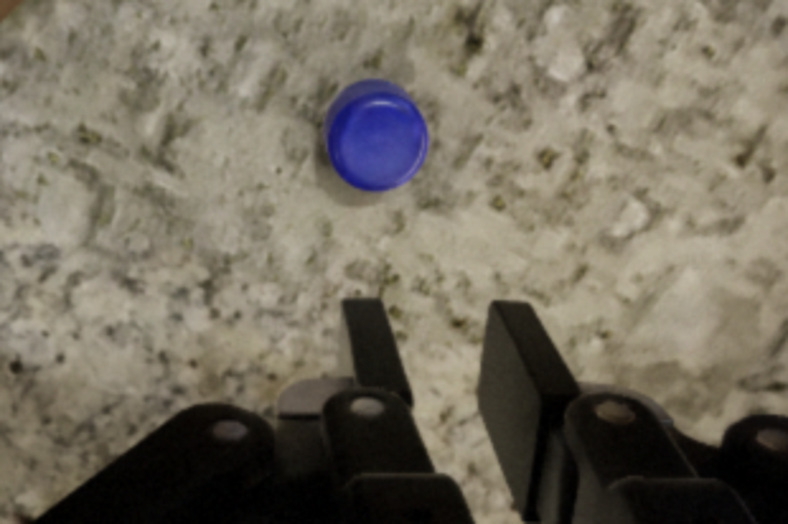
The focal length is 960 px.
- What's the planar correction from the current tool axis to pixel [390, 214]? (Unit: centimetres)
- 1.3 cm to the right, then 2.2 cm down.
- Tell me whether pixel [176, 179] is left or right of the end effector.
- Left.
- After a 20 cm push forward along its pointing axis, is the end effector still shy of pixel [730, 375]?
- No.
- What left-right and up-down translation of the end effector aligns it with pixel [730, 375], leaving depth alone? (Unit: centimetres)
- 13.6 cm to the right, then 8.1 cm down.
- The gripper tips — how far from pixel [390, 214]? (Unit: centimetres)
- Around 14.9 cm.
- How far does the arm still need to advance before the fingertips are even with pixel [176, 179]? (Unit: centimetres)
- Around 14.7 cm.
